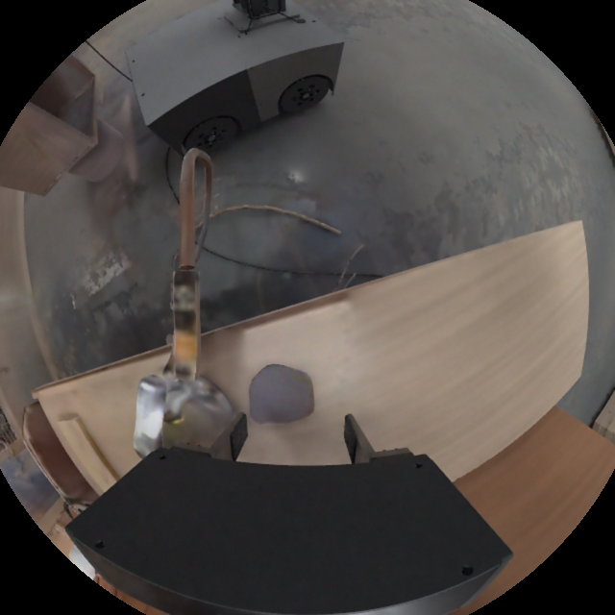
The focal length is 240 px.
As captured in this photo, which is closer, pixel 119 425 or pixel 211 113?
pixel 119 425

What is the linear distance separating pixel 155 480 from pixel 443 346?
0.273m

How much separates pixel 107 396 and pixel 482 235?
1.207 meters

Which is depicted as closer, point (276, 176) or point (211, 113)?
point (211, 113)

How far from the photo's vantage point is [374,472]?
0.096 meters

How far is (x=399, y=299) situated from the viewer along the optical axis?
22.2cm

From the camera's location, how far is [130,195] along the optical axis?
706 millimetres

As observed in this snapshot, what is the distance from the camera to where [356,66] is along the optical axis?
2.091 ft

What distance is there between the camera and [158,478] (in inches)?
3.06

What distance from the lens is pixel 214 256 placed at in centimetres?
76.1

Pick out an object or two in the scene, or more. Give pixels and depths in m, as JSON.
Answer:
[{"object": "copper-brown hose", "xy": [188, 222], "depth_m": 0.166}, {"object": "pale wooden board", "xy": [91, 464], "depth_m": 0.244}]

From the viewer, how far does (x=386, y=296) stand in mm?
221

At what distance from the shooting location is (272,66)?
15.16 inches

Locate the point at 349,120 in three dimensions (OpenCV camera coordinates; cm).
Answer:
(15.5, -69.4, 69.0)

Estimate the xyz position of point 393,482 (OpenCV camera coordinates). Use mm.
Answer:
(40, 81, 85)

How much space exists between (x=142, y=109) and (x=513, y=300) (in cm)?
87.5

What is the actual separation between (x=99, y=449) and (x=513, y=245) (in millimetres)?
702

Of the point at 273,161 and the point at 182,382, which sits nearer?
the point at 182,382
